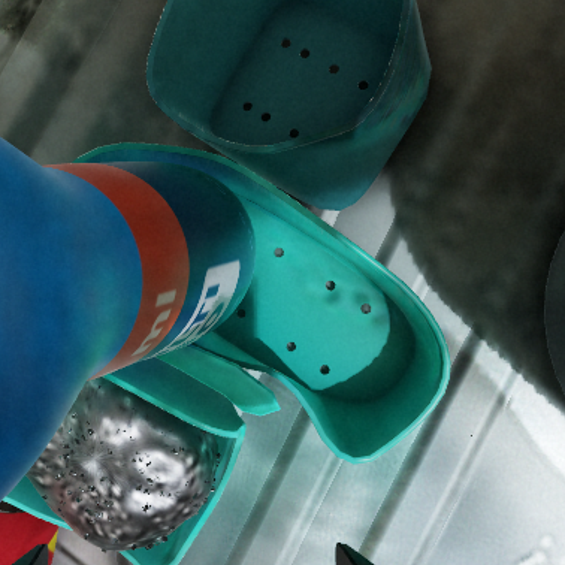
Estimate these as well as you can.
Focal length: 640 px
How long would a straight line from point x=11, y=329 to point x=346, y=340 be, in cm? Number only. 22.1
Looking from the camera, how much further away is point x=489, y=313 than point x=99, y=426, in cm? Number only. 3.9
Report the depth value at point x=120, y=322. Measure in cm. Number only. 12.3
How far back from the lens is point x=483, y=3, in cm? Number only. 27.4
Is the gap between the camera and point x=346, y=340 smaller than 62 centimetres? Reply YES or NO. YES
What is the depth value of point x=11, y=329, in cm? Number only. 6.9
